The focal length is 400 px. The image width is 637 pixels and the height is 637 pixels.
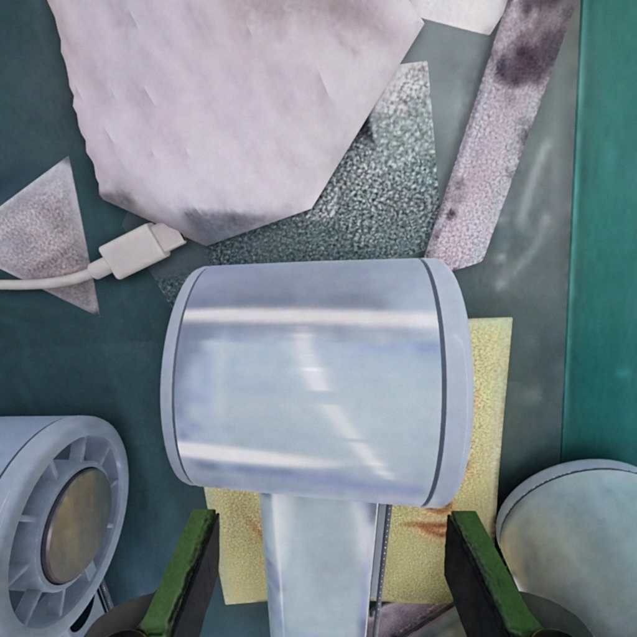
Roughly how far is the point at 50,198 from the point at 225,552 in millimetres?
138

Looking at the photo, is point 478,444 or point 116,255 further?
point 478,444

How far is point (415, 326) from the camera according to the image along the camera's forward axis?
75 mm

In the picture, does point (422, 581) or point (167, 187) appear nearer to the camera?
point (167, 187)

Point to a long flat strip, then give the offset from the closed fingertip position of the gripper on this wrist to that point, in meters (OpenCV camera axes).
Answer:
(511, 119), offset (0.048, -0.120, -0.021)

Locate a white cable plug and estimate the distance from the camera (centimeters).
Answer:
(123, 257), 11.5 centimeters

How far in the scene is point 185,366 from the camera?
0.250ft

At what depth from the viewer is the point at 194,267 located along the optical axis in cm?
12.2

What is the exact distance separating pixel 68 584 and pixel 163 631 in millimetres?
49

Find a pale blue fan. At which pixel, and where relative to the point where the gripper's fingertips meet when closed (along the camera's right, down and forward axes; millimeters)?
(257, 367), offset (-16, -57, -54)

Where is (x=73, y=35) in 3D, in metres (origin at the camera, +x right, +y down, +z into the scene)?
(-0.058, -0.067, 0.095)

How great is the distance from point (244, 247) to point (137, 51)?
0.172 feet

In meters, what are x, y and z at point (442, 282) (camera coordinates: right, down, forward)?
(0.025, -0.007, 0.081)

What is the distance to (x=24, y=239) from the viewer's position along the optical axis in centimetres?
11.9

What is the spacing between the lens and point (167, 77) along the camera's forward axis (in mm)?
93

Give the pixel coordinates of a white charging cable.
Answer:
(8,283)

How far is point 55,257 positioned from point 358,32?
0.105m

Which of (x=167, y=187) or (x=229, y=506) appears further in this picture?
(x=229, y=506)

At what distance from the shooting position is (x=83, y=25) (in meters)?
0.095

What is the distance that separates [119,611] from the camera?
0.090 m

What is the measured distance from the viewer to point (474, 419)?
0.137 m
